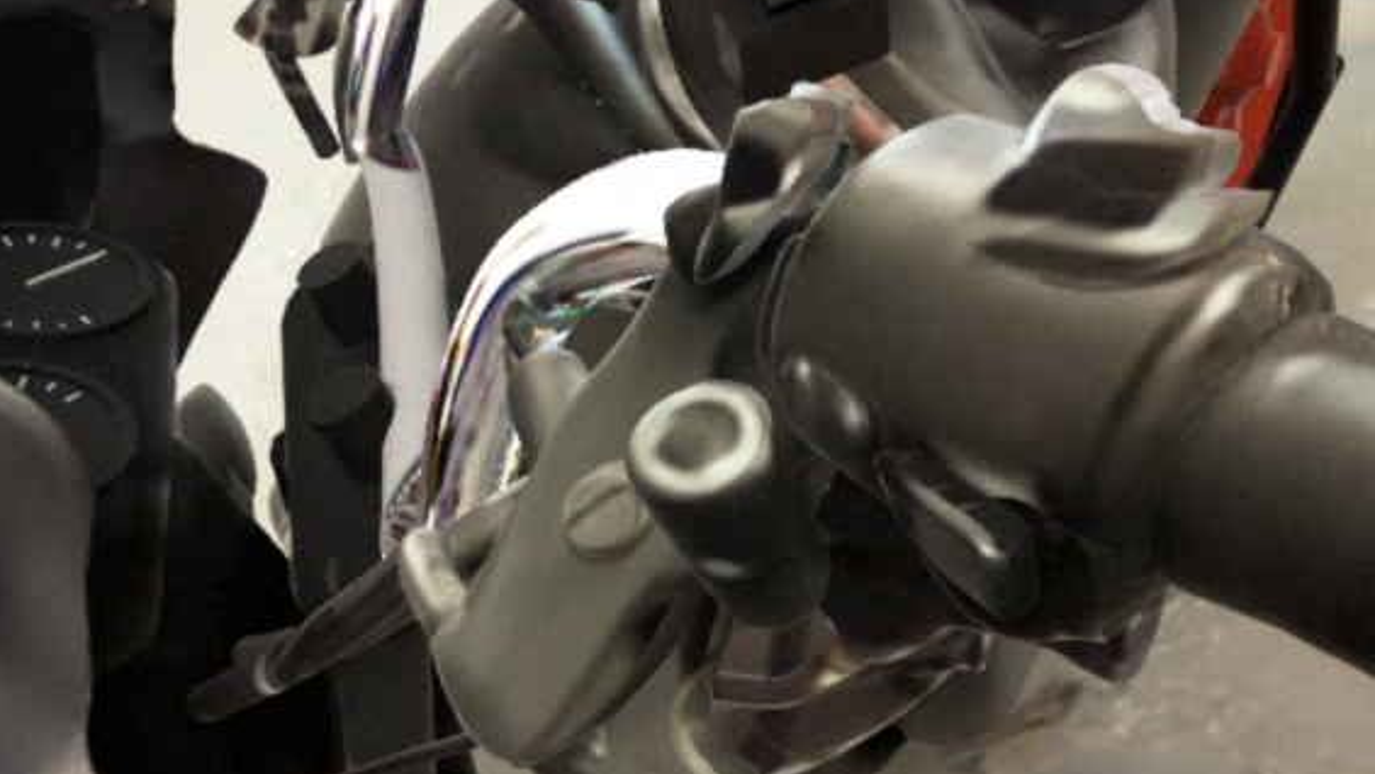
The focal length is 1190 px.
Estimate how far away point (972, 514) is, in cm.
13.7
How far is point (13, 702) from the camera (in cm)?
25.5
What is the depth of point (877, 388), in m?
0.15
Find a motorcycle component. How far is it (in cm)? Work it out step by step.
Position in the image: (1101, 139)
Edges: (1044, 105), (1236, 167)
Apparent size = √((1236 − 1044)² + (167 − 105)²) = 202 px
Physical size ≈ 2.4 cm
Depth = focal length × physical size ÷ apparent size = 1190 × 2.4 ÷ 202 = 14.1 cm
